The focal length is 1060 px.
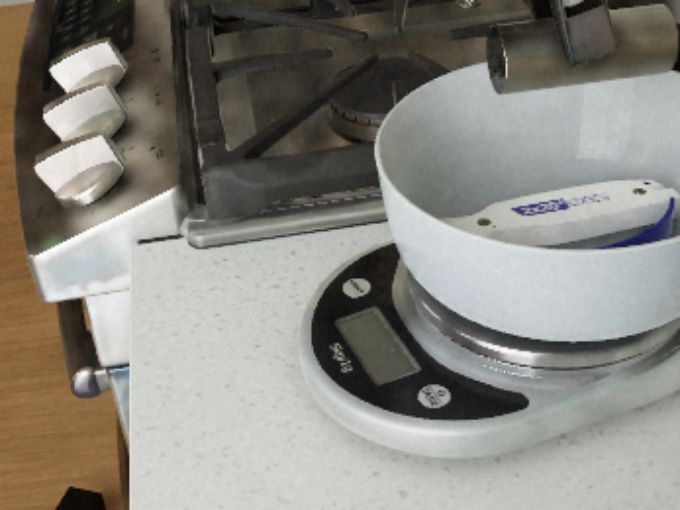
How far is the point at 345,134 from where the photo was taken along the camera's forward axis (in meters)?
0.759

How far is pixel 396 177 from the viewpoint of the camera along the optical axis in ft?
1.769

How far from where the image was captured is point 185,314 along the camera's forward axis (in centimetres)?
58.7

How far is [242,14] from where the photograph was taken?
0.810 metres

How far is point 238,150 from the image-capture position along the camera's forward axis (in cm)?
63.5

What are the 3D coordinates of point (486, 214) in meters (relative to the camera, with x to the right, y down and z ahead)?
(0.075, -0.020, 0.540)

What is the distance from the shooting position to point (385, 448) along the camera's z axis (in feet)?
1.636

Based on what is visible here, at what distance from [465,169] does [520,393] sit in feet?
0.476

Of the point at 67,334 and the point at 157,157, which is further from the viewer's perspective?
the point at 67,334

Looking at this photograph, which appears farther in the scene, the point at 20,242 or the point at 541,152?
the point at 20,242

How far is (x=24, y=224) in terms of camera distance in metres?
0.678

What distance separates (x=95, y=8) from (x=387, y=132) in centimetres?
50.5

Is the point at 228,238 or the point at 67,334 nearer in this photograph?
the point at 228,238

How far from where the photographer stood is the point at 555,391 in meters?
0.486

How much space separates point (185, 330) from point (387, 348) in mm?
120

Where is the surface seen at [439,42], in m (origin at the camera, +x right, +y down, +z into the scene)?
(0.086, -0.183, 0.908)

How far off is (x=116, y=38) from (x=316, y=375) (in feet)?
1.488

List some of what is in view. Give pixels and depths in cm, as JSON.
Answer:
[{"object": "range knob", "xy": [93, 153], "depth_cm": 65.3}, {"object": "metal cylinder", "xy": [535, 40], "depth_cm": 45.9}]
